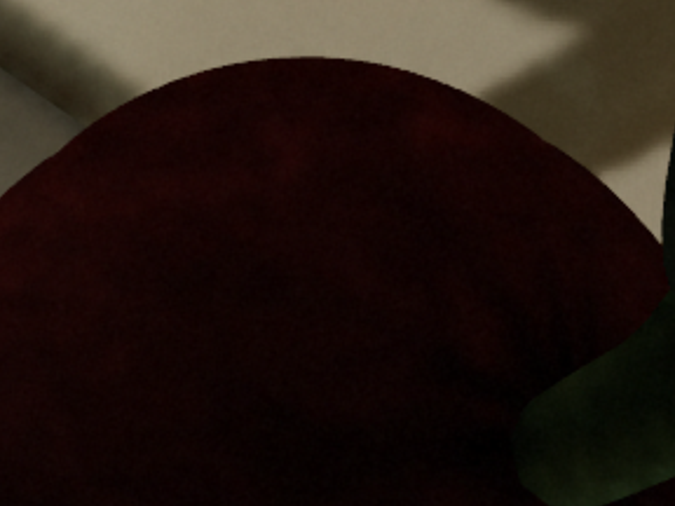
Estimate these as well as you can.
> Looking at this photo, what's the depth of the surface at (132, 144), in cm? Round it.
about 13 cm
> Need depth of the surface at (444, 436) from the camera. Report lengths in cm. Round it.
about 12 cm
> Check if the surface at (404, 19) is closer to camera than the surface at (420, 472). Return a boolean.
false
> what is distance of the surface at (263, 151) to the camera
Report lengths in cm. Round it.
about 13 cm
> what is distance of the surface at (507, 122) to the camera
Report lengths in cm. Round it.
about 14 cm
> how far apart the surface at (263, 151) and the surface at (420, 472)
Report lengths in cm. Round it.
about 3 cm
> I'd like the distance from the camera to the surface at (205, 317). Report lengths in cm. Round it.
about 12 cm
